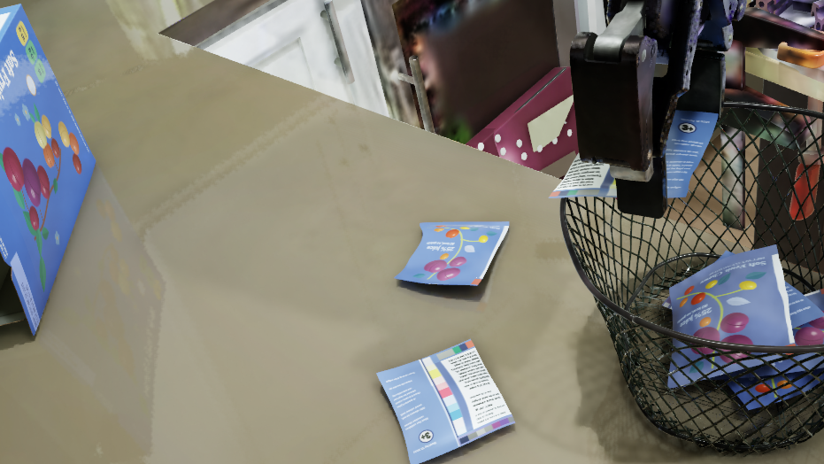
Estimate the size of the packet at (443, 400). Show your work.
Actual size ≈ 6.3 cm
Edges: (397, 418), (493, 382)
Apparent size = √((493 − 397)² + (418 − 382)²) = 103 px
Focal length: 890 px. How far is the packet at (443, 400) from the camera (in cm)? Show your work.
Distance = focal length × actual size / apparent size = 890 × 6.3 / 103 = 54.4 cm
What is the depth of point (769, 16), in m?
0.733
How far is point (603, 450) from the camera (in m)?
0.495
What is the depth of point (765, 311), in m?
0.488
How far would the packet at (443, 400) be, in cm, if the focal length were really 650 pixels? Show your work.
Distance = focal length × actual size / apparent size = 650 × 6.3 / 103 = 39.8 cm
